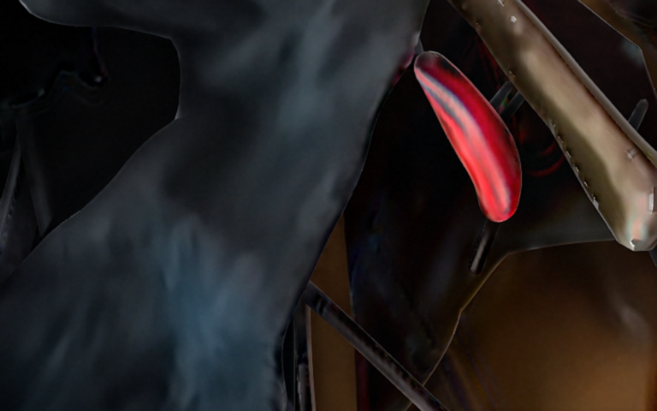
Query: Say the depth of the red tool handle seen at <464, 125>. In millimetres, please. Leave out the unit.
Result: 272
Query: I'd like to know the distance between point <530, 373> and point <535, 295>. In millimetres, please. Leave out the unit.
Result: 34
Query: Please report the distance between the lens and point <103, 278>. In millimetres, please. Leave out the unit.
Result: 284
Query: Quick sanity check: point <308, 23> more than 700 mm out from the camera? (yes/no)
Result: no
Query: Can you tell if point <530, 373> is more than 400 mm away from the camera? (yes/no)
Result: no
Query: What's the length of the vector from the red tool handle seen at <464, 125> to point <103, 278>, in millimetres? Leave out the unit.
Result: 146
Query: What depth would a depth sensor at the camera report for point <535, 295>, in millimetres? Leave out the unit.
Result: 309
Query: Estimate the distance between the camera and point <605, 266>. In millimetres, please. Leave out the unit.
Result: 309
